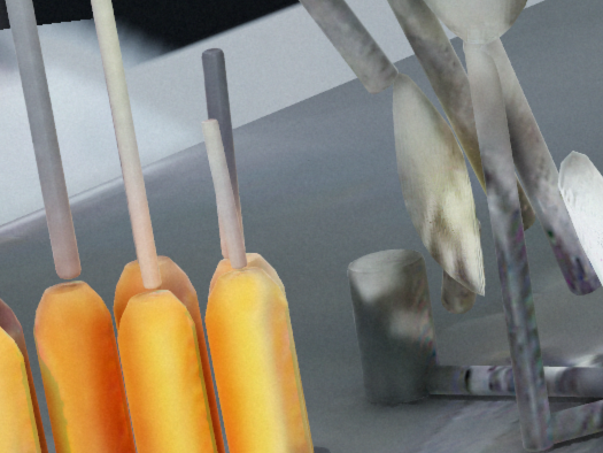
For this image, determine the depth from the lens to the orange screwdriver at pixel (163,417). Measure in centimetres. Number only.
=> 59.9
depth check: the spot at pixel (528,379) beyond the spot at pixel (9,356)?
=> Yep.
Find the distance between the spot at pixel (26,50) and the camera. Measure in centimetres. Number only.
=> 60.1
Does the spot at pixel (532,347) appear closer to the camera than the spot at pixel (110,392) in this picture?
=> Nope.
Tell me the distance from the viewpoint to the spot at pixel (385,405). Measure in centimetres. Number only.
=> 78.7
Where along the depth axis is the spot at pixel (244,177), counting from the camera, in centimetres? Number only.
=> 101.4
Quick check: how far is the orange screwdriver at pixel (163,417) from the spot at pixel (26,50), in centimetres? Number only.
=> 6.0
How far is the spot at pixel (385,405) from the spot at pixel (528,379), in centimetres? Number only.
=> 6.0
